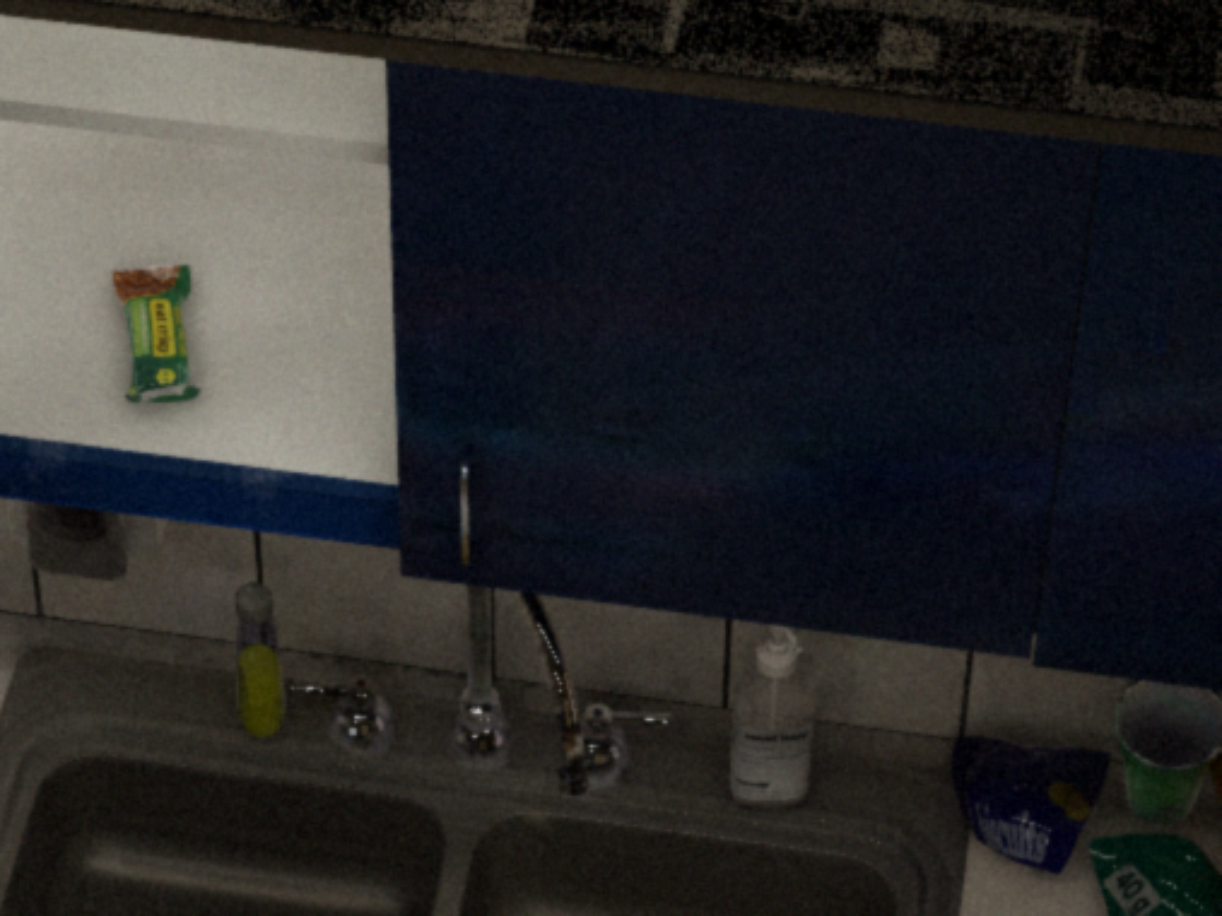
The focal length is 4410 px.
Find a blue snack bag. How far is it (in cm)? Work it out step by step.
Position in the image: (1001, 808)
Endpoints: (1013, 860), (1032, 747)
Apparent size = sqrt((1032 - 1013)^2 + (860 - 747)^2) = 115 px
Real size ≈ 10.0 cm
Distance = focal length * real size / apparent size = 4410 * 10.0 / 115 = 383.5 cm
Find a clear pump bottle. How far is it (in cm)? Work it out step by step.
Position in the image: (758, 767)
Endpoints: (733, 715), (811, 715)
Apparent size = 811 - 733 = 78 px
Real size ≈ 6.4 cm
Distance = focal length * real size / apparent size = 4410 * 6.4 / 78 = 361.8 cm
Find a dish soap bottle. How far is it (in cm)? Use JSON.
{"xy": [263, 680], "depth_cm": 373.8}
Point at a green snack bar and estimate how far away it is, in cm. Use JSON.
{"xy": [153, 333], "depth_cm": 321.2}
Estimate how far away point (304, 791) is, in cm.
377.9
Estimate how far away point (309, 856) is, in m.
3.832
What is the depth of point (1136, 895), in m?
3.610
